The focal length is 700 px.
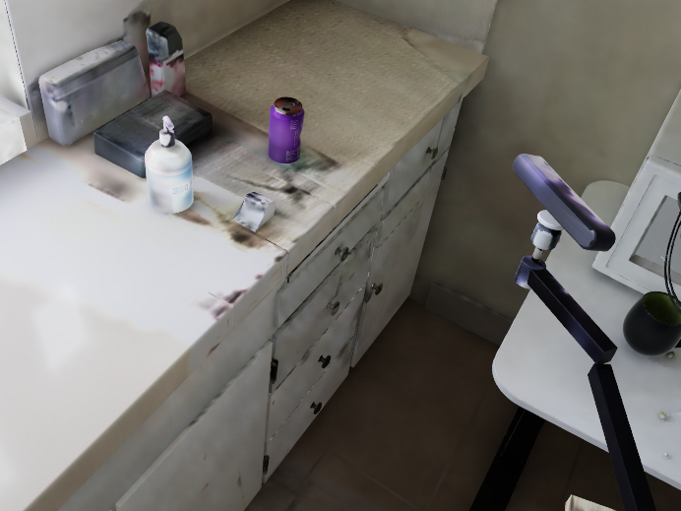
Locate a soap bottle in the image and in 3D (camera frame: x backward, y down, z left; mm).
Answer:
(160, 183), at (-1187, -122, 305)

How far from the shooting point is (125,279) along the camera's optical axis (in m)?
1.114

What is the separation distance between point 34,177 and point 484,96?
115.5cm

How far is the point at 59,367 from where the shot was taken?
0.984 meters

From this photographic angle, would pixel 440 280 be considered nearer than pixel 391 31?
No

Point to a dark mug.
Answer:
[655,310]

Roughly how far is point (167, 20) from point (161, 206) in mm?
511

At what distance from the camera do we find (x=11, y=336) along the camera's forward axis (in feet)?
3.325

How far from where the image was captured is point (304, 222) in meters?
1.254

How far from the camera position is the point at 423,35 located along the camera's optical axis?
1.834 metres

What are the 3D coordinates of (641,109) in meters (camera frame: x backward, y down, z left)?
(-1.687, -0.349, -0.720)

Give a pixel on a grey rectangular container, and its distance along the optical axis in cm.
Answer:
(79, 103), 131.5 cm

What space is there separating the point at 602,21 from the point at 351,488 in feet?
4.420

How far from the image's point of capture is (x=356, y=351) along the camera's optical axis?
2.087 m

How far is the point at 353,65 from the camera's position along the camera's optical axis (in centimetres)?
167.6

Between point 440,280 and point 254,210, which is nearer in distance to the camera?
point 254,210

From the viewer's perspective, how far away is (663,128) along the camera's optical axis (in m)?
1.426

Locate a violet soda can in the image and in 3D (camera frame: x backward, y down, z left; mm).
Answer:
[289,119], at (-1299, -252, 94)

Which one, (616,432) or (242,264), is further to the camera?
(242,264)

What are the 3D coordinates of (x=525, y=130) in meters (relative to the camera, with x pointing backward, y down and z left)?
(-1.873, -0.333, -0.491)

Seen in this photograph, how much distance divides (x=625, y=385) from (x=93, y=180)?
1.064m
